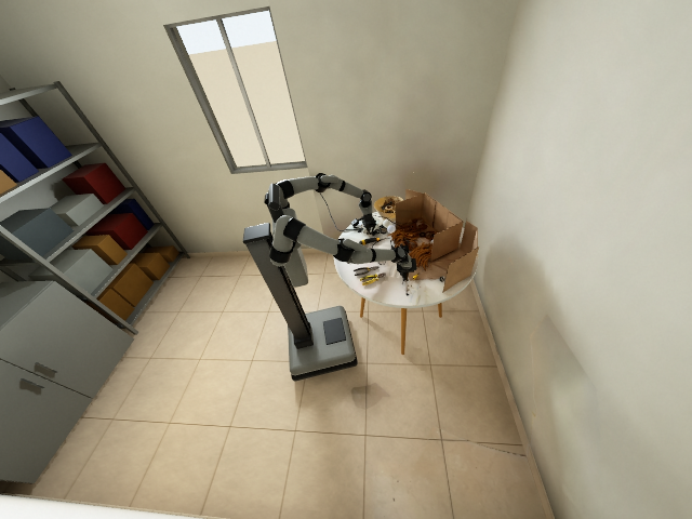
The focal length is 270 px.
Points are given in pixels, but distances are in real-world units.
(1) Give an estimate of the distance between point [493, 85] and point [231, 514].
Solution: Approximately 3.04 metres.
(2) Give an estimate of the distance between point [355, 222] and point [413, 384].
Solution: Approximately 1.20 metres.
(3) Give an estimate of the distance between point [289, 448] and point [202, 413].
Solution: Approximately 0.70 metres.
